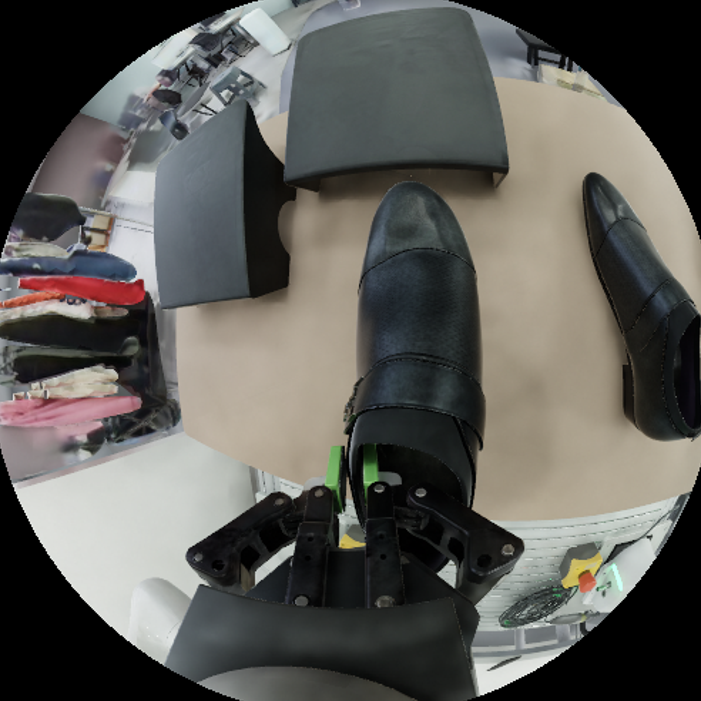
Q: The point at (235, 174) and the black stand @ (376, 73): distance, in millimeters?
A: roughly 180 millimeters
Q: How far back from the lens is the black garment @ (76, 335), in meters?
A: roughly 0.551 meters
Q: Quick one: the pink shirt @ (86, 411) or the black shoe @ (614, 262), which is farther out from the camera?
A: the pink shirt
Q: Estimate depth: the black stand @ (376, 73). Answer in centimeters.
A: roughly 13.8 centimeters
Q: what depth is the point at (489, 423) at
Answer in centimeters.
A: roughly 21.8 centimeters
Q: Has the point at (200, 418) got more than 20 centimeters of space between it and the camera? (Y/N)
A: Y
